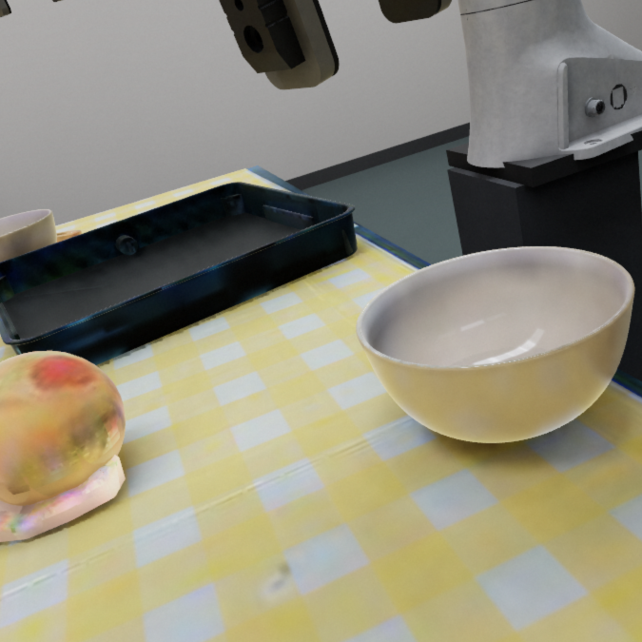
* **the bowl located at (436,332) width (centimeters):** 10.0
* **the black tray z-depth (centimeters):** 48.3
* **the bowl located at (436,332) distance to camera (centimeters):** 35.3
